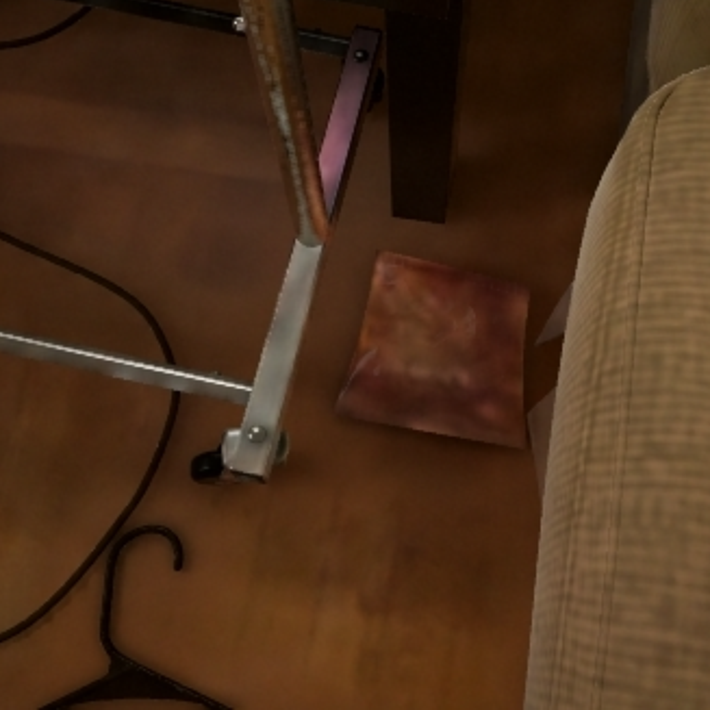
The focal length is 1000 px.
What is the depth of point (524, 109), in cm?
91.6
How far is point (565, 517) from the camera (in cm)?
36.4
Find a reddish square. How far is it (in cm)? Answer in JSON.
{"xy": [454, 374], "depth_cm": 78.6}
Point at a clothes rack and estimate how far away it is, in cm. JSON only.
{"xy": [359, 81], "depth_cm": 76.8}
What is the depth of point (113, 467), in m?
0.79
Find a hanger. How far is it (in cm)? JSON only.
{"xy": [120, 682], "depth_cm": 72.9}
